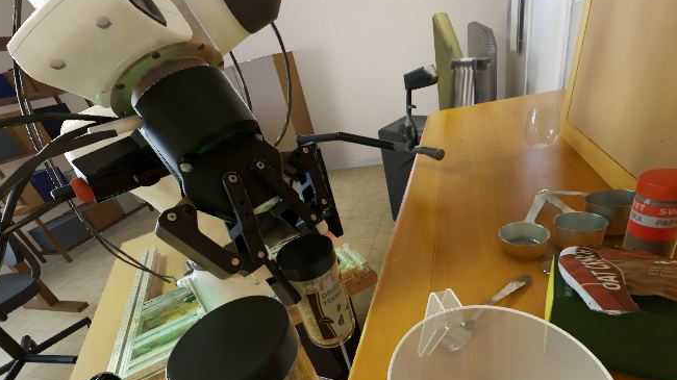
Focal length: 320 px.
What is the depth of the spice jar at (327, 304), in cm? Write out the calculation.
Real size ≈ 4.2 cm
Edge pixels: (297, 313), (348, 298)
Apparent size = √((348 - 297)² + (313 - 298)²) = 53 px
Depth = focal length · real size / apparent size = 320 · 4.2 / 53 = 25.4 cm
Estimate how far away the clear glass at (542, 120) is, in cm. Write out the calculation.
Real size ≈ 11.4 cm
Edge pixels: (542, 103), (542, 148)
Apparent size = 148 - 103 = 45 px
Depth = focal length · real size / apparent size = 320 · 11.4 / 45 = 81.1 cm
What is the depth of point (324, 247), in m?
0.235
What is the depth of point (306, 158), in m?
0.271
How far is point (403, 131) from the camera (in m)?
0.768
